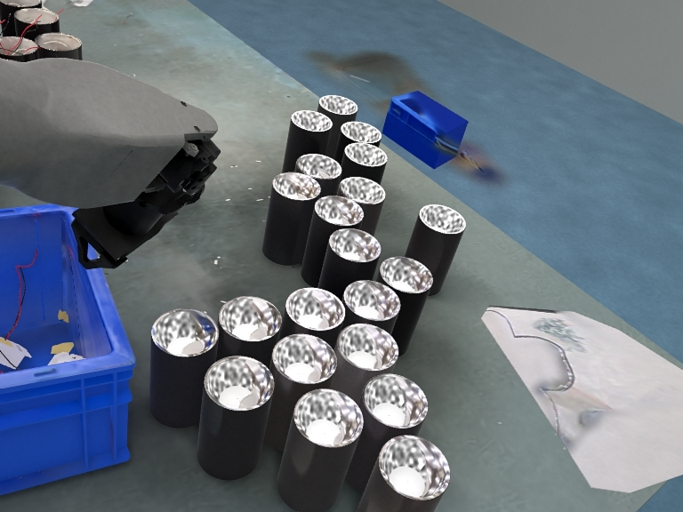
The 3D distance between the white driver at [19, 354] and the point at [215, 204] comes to 534 mm.
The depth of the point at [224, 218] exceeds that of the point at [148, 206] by 693 mm.
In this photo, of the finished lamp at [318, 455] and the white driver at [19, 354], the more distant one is the white driver.
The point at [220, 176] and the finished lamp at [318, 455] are 815 mm apart.
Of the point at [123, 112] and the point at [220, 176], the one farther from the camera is the point at [220, 176].
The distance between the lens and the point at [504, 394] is 1142 mm.
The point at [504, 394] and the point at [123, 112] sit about 833 mm from each other.
